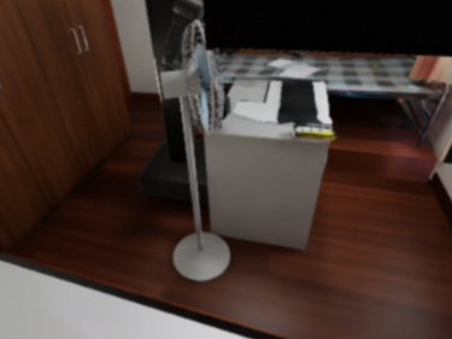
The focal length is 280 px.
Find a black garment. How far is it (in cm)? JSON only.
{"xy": [293, 99], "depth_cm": 164.8}
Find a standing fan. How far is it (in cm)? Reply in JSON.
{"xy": [200, 259], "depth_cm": 162.5}
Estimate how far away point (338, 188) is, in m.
2.099
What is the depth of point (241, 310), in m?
1.422
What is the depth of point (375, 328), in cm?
131.3
